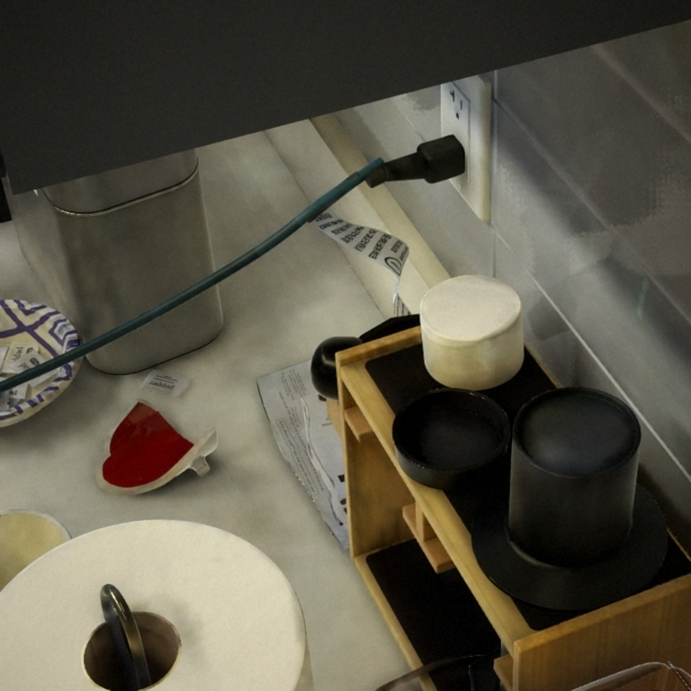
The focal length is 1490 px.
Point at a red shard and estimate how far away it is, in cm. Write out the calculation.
Pixel: (141, 444)
Opposite edges: (107, 438), (201, 475)
Apparent span = √((201 - 107)² + (475 - 438)²) = 101 px
True span ≈ 7.9 cm
Distance from the camera = focal length · true span / apparent span = 1490 · 7.9 / 101 = 116.5 cm
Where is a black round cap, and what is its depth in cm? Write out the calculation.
Pixel: (445, 431)
Opposite edges: (392, 439), (509, 439)
Apparent span = 509 - 392 = 117 px
True span ≈ 6.7 cm
Distance from the camera = focal length · true span / apparent span = 1490 · 6.7 / 117 = 85.3 cm
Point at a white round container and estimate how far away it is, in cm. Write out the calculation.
Pixel: (465, 328)
Opposite edges: (422, 334), (522, 331)
Apparent span = √((522 - 422)² + (334 - 331)²) = 100 px
True span ≈ 6.1 cm
Distance from the camera = focal length · true span / apparent span = 1490 · 6.1 / 100 = 90.9 cm
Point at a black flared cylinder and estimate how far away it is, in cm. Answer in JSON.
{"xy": [587, 459], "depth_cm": 75.6}
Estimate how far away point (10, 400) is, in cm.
121.1
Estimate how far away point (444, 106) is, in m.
1.024
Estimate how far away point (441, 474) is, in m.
0.844
